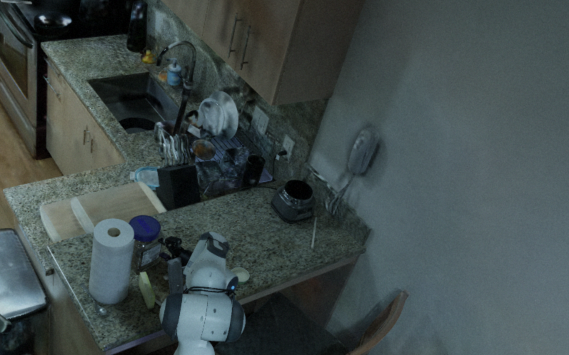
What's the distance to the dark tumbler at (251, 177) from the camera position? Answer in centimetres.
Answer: 284 cm.
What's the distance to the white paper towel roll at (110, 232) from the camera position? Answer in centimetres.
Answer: 206 cm.
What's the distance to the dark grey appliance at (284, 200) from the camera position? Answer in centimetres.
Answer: 269 cm.
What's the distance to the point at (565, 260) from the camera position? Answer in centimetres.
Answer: 202 cm.
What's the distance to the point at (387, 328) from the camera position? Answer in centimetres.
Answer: 229 cm.
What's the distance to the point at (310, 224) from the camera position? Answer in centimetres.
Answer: 275 cm.
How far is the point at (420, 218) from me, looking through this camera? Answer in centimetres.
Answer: 245 cm.
